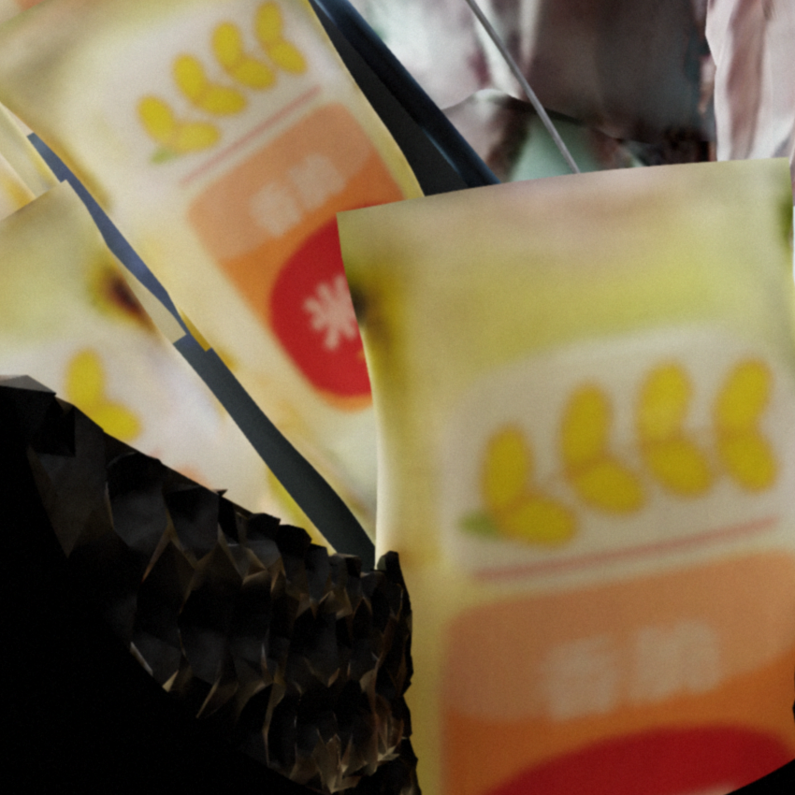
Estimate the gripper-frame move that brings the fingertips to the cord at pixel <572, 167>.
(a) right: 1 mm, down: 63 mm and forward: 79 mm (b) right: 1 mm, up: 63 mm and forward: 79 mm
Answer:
(b) right: 1 mm, up: 63 mm and forward: 79 mm
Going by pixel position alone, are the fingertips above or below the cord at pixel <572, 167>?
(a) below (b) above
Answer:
(a) below
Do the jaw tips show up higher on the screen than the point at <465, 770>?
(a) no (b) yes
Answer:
(b) yes
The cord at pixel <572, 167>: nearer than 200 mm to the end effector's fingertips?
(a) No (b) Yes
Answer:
(b) Yes
